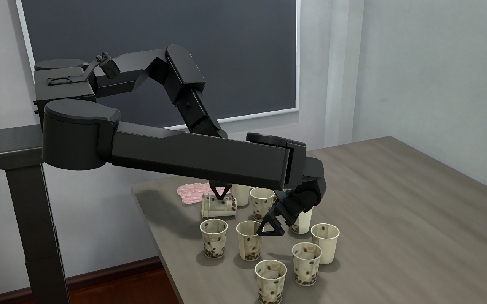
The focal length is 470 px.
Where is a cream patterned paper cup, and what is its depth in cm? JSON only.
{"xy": [273, 291], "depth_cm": 113.4}
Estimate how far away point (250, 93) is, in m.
2.292
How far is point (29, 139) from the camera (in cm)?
104.6
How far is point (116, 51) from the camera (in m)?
1.979
